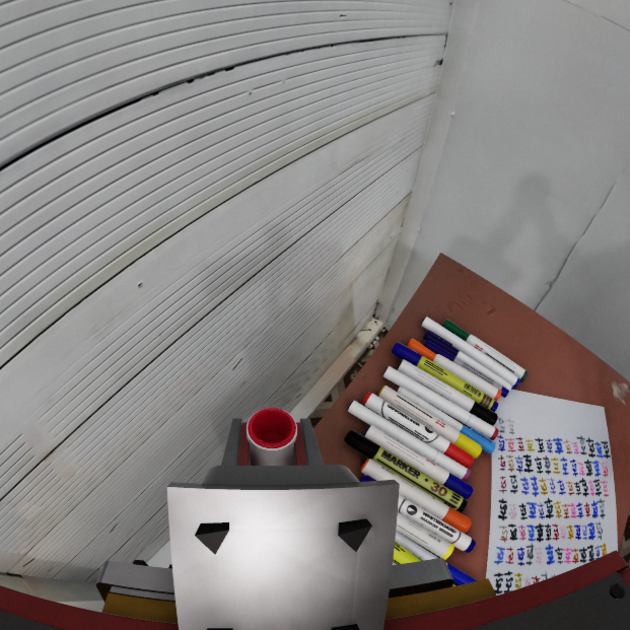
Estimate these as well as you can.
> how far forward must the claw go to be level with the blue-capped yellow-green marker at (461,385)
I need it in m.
0.250
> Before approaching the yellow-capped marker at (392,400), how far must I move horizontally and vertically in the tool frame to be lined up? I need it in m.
right by 0.138 / down by 0.114
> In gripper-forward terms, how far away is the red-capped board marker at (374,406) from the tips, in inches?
9.3
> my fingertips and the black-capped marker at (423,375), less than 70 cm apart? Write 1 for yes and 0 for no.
1
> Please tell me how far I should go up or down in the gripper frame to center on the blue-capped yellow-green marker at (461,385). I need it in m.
down by 0.104
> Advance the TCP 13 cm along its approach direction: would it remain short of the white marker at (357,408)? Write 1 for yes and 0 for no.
1
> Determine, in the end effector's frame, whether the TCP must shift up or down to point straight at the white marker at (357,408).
down
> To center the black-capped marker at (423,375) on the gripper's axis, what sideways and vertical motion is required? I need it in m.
right by 0.181 / down by 0.096
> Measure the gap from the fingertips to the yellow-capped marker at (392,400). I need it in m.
0.299
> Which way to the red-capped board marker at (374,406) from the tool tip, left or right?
right
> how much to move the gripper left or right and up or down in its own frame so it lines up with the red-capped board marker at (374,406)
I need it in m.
right by 0.117 / down by 0.118
